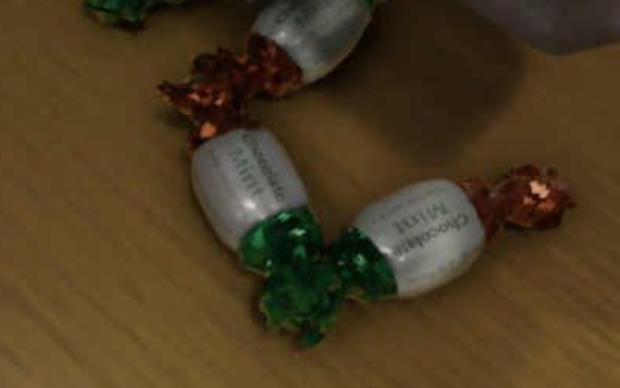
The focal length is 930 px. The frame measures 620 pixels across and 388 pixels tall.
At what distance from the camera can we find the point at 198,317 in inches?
6.86

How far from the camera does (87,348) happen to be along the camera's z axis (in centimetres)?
17.0

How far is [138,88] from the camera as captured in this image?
19.9cm

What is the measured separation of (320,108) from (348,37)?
16 millimetres

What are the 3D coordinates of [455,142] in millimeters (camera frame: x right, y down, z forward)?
(31, -11, 197)

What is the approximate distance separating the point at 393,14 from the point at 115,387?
0.105 meters

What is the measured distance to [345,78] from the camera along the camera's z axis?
20.4 centimetres

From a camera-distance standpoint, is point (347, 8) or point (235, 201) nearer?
point (235, 201)

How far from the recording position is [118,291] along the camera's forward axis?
17.6 centimetres

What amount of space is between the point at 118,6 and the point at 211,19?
0.022 meters

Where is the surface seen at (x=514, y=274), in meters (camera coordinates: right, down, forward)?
(0.040, 0.016, 0.183)

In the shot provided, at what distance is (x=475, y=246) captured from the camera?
6.74 inches

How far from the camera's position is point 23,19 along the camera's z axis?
206 millimetres

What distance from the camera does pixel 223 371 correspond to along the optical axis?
0.169 m

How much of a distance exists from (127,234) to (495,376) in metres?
0.075

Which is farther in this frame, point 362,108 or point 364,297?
point 362,108

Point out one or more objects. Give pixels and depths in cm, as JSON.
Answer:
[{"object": "wrapped mint", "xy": [308, 50], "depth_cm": 19.1}]

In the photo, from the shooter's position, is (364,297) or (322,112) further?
(322,112)
